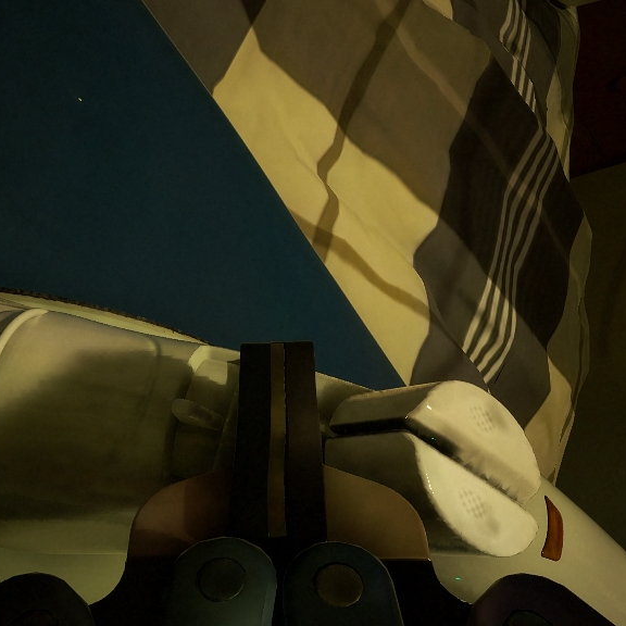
Along the gripper's pointing direction, would the spot at 177,263 lie beyond a 10 inches advance? True or false? false
Compare the spot at 15,178 and the spot at 76,94: which is nearer the fingertips? the spot at 15,178
On which side, left or right, of the fingers is the spot at 177,263? left
